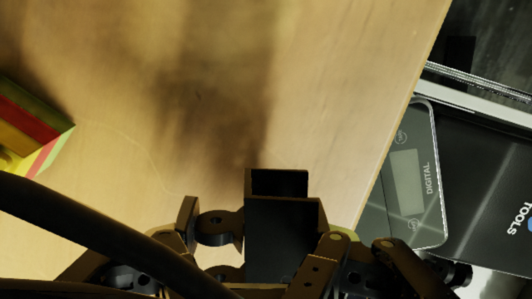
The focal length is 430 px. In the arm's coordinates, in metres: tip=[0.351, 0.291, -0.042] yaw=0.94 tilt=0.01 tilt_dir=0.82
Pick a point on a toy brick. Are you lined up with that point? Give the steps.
Toy brick: pixel (19, 118)
Where the gripper would land: (254, 180)
Offset right in the image ≈ -0.115 m
Offset up in the image ≈ 0.046 m
Image right, in the arm's axes = (cos(yaw), sin(yaw)) = (cos(0.94), sin(0.94)) = (0.590, 0.808)
Image up, in the arm's axes = (-sin(yaw), cos(yaw)) = (-0.808, 0.590)
Move = offset right × image right + offset up × image up = -0.115 × (0.590, 0.808) + 0.046 × (-0.808, 0.590) = (-0.105, -0.066) m
Target = tip + move = (0.351, 0.291) + (-0.105, -0.066) = (0.246, 0.225) m
Distance to move = √((-0.105)² + (-0.066)²) = 0.124 m
Lined up (within 0.02 m)? 0.124 ≥ 0.02, so no
